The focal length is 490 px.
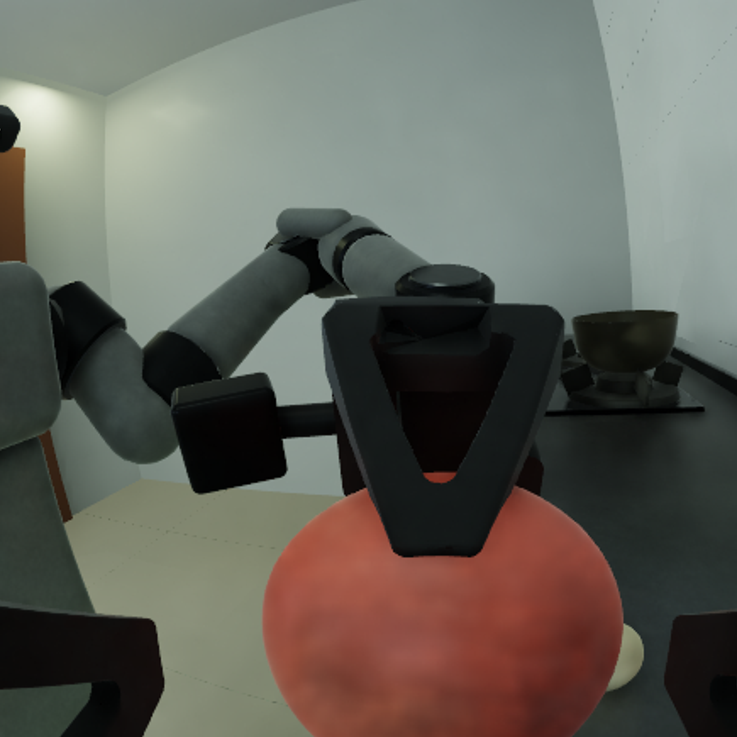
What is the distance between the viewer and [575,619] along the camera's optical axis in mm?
72

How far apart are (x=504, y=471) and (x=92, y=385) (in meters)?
0.385

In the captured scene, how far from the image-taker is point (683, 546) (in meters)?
0.351

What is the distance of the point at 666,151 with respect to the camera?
1.131 metres

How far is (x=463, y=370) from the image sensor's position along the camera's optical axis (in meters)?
0.126

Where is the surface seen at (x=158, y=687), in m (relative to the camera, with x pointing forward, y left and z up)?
(0.068, 0.038, -0.055)

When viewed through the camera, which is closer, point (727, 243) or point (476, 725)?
point (476, 725)

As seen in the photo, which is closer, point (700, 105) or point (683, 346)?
point (700, 105)

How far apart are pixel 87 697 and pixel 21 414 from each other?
0.256m

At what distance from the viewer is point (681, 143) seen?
98.9 centimetres

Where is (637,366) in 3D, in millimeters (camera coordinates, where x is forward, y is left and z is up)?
(777, -474, 6)

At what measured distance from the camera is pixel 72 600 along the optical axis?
0.330m

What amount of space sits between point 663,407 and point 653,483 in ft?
1.044

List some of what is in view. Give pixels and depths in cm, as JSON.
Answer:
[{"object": "wok", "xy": [602, 334], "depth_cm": 78.3}, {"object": "red tomato", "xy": [421, 658], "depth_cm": 6.8}]

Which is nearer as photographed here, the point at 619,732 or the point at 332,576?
the point at 332,576

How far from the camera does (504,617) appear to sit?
0.228ft

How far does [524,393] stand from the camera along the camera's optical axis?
105 millimetres

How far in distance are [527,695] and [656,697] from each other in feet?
0.780
